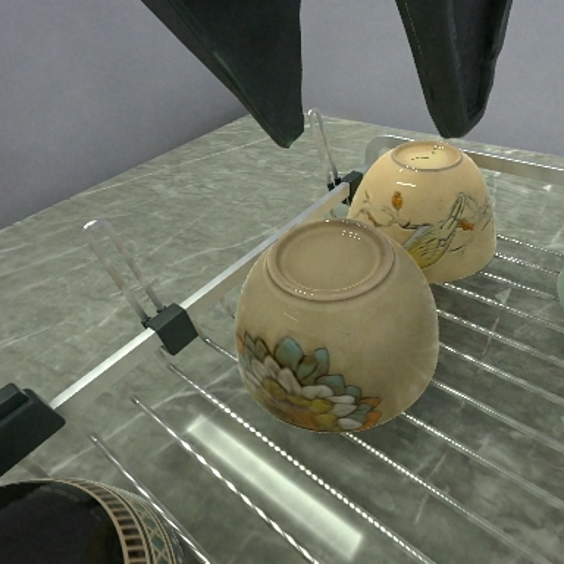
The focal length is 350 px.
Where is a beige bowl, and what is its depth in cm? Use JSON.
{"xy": [306, 309], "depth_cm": 14.5}
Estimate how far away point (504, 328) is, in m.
0.260
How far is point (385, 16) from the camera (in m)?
0.479
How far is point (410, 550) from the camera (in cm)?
13.1
